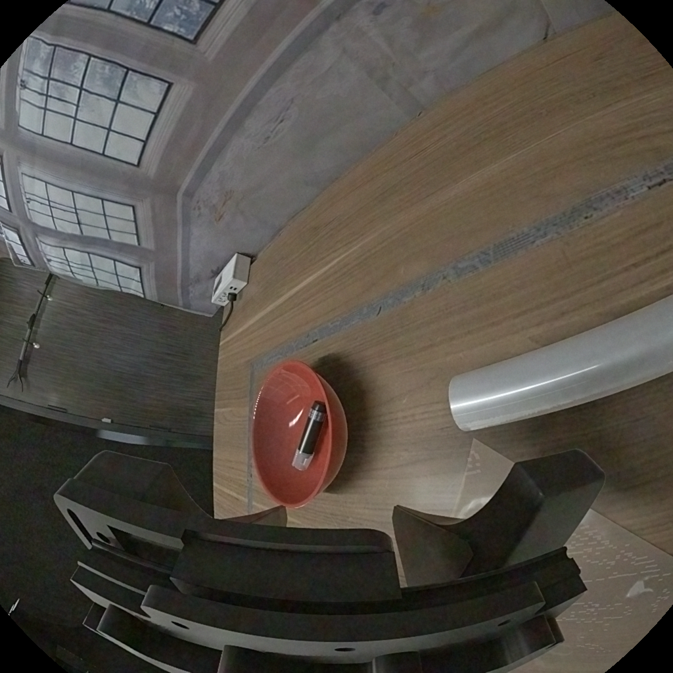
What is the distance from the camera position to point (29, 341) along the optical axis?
3.415ft

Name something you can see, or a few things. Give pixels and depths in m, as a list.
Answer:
- black marker (312, 434): 0.315 m
- white power outlet box (240, 274): 0.629 m

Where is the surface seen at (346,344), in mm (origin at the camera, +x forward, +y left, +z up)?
(342, -11, -9)

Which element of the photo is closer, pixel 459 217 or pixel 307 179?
pixel 459 217

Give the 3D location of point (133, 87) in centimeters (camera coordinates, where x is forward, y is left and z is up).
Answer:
(22.5, 26.7, 32.7)

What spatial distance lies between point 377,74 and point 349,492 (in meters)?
0.50

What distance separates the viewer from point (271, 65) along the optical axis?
246 mm

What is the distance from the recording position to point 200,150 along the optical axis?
358 mm

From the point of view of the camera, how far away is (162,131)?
12.04 inches

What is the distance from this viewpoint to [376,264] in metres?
0.33

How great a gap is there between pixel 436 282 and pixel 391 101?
10.96 inches

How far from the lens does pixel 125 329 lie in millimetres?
1491

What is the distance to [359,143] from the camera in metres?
0.39

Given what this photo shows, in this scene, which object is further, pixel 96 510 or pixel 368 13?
pixel 368 13

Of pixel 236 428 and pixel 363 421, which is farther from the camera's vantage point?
pixel 236 428

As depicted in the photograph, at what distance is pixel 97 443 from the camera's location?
118.4cm

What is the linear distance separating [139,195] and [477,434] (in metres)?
0.62

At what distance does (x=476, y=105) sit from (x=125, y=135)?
1.594 feet
